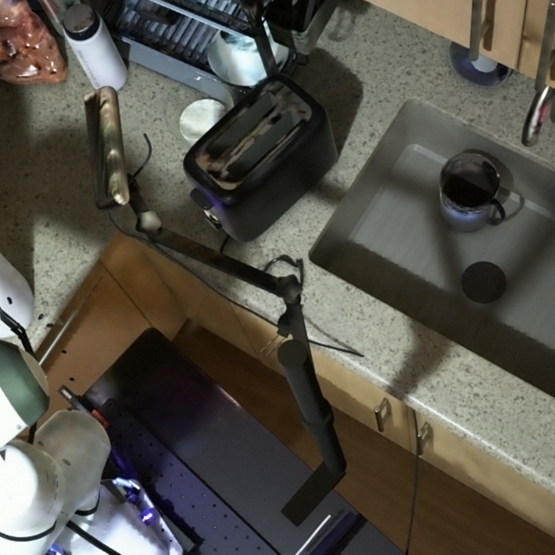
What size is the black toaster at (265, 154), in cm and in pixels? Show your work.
Physical size ≈ 26.3 cm
Opposite edges: (204, 211), (319, 104)
Size in the image = √((319 - 204)² + (211 - 104)²) = 157 px
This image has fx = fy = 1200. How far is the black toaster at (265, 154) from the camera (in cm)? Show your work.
Depth = focal length · physical size / size in the image = 1200 · 26.3 / 157 = 201.0 cm
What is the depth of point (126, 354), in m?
2.14
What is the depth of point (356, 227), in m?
2.36
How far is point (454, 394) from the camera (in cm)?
200.6
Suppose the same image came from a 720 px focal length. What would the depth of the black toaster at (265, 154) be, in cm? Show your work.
Depth = focal length · physical size / size in the image = 720 · 26.3 / 157 = 120.6 cm
